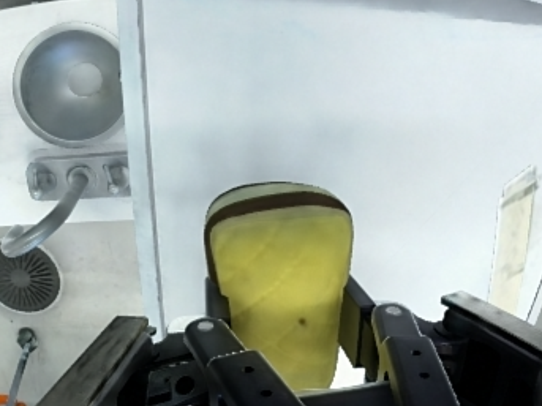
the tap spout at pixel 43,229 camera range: 17 in.
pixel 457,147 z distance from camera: 9 in.
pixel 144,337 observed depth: 4 in.
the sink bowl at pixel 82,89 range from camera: 24 in.
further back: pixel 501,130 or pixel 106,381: Pixel 501,130.
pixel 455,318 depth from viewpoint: 5 in.
